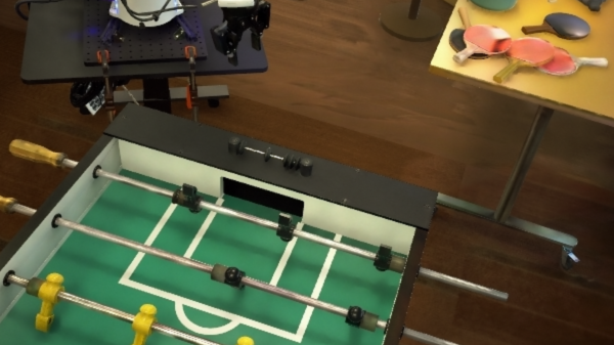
Guess how far point (166, 50) is from the lens.
In camera coordinates, point (166, 50) has a depth of 6 feet.
Guess how far the red paddle at (478, 41) is from the lens.
In camera coordinates, the red paddle at (478, 41) has a depth of 7 feet.
Guess how far the dark blue paddle at (565, 25) is from the lens.
In camera coordinates, the dark blue paddle at (565, 25) has a depth of 7 feet.
Guess how far the foosball rod at (281, 227) is from the lens.
In camera coordinates, the foosball rod at (281, 227) has a depth of 5 feet.
Guess how far point (352, 281) is from the lens.
In camera coordinates, point (352, 281) has a depth of 5 feet.
Guess how far point (38, 154) is from the lens.
In camera coordinates, point (38, 154) has a depth of 5 feet.
How far are the foosball rod at (281, 227) and the red paddle at (478, 41) from each other?
The Euclidean distance from the foosball rod at (281, 227) to the red paddle at (478, 41) measures 3 feet.
Is point (80, 109) farther from the camera than point (270, 297)? (Y/N)
Y
